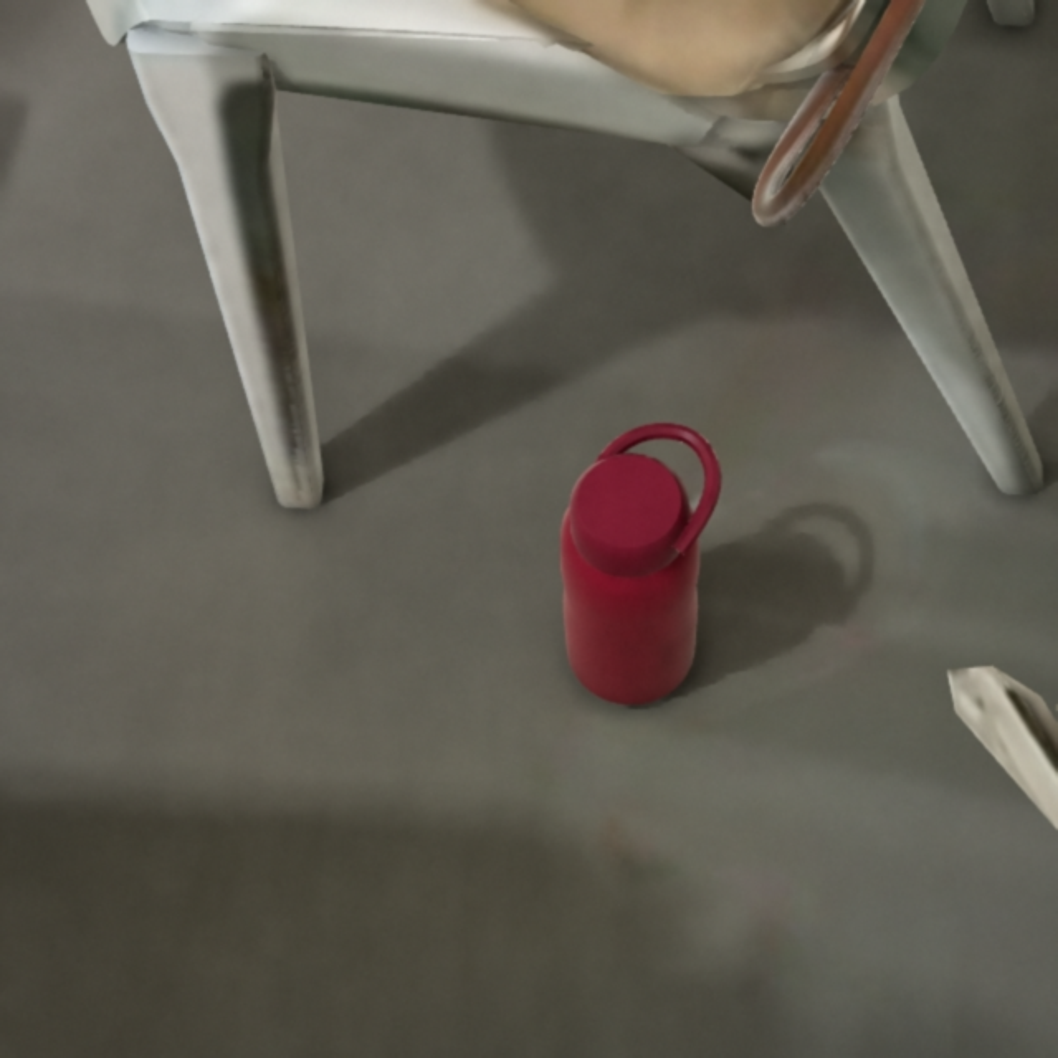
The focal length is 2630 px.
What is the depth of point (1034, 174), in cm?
149.9
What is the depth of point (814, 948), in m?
1.31
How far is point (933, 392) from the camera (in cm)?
144.1
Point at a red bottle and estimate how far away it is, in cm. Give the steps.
Position in the image: (615, 633)
Opposite edges: (564, 605), (697, 605)
Span in pixels = 697 - 564 = 133 px
True span ≈ 6.6 cm
Distance from the camera = focal length * true span / span in pixels = 2630 * 6.6 / 133 = 130.5 cm
